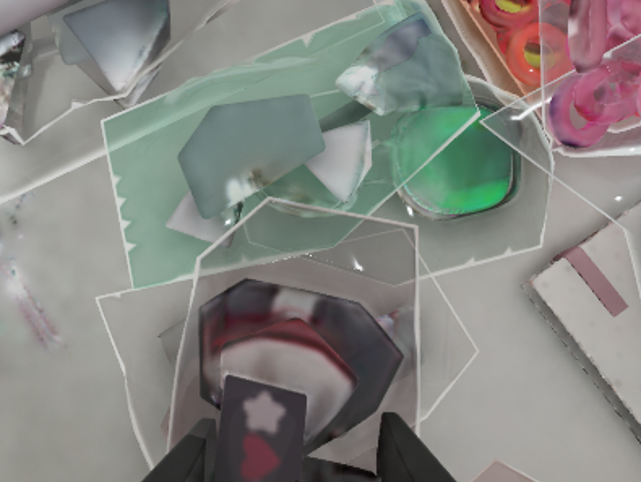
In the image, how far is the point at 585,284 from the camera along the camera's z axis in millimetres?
188

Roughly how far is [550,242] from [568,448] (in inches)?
2.89

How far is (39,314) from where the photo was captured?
191mm

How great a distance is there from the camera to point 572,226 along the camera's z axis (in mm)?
205

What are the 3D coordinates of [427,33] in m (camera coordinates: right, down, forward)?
(0.036, -0.069, 0.184)

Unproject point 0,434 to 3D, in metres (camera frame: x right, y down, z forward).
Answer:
(-0.110, 0.067, 0.180)

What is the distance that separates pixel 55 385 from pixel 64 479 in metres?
0.032

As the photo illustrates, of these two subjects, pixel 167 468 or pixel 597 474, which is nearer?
pixel 167 468

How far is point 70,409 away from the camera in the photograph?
0.183 metres

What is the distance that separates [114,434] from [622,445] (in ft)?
0.578

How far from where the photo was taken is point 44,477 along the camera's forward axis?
17.8cm

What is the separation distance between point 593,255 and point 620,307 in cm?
2.0

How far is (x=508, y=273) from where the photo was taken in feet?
0.656

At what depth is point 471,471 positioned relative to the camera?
18.3 centimetres

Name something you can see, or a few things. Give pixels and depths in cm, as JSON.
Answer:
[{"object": "green plastic packet", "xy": [305, 93], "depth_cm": 16.4}]

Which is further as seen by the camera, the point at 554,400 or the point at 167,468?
the point at 554,400

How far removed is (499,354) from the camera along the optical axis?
19.3 centimetres
